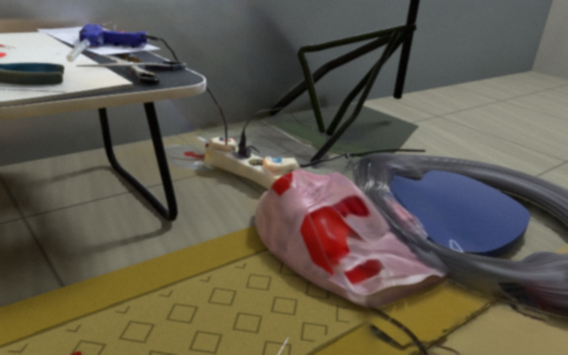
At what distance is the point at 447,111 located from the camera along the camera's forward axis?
1.600m

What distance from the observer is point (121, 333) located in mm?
586

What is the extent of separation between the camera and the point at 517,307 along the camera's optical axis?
698mm

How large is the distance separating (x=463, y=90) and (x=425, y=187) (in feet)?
3.668

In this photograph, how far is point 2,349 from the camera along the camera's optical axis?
54.9 cm

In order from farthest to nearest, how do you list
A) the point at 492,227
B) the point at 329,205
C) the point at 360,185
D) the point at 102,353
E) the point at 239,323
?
1. the point at 360,185
2. the point at 492,227
3. the point at 329,205
4. the point at 239,323
5. the point at 102,353

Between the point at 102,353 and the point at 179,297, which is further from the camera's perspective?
the point at 179,297

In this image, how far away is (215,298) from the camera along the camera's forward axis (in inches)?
25.83

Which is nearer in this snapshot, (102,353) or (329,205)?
(102,353)

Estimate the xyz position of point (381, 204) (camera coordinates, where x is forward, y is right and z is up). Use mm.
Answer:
(848, 169, -47)

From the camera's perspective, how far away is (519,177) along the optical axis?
1019mm

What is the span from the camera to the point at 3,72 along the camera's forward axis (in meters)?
0.594

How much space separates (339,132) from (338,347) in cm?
64.7

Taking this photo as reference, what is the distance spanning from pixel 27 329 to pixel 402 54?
113.3 cm

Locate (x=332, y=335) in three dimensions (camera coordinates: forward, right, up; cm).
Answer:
(61.2, 6.1, -19.7)

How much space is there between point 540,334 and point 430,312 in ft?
0.472

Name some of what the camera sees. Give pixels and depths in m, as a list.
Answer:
- clear glue stick (82, 43): 0.792 m
- black handled scissors (148, 77): 0.693 m
- flat blue sheet (441, 216): 0.851 m
- pink plastic bag (388, 262): 0.707 m

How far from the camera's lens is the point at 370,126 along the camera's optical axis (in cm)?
138.6
